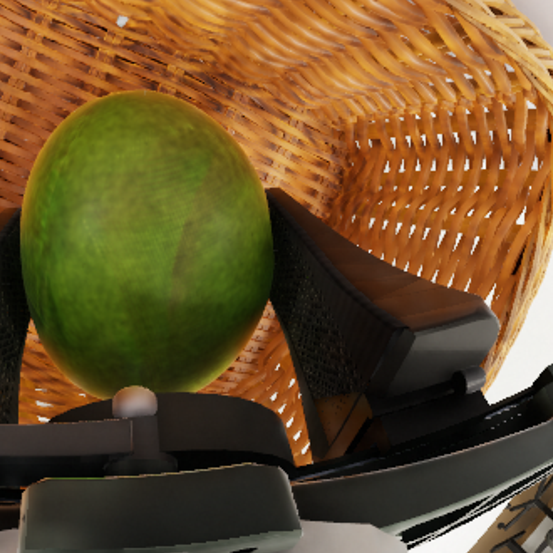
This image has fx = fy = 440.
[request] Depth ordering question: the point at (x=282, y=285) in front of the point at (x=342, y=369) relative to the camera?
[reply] no
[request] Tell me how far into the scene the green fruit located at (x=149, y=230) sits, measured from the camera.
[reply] 79 mm
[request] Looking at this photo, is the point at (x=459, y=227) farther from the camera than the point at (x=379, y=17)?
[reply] yes
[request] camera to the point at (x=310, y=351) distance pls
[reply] 98 mm
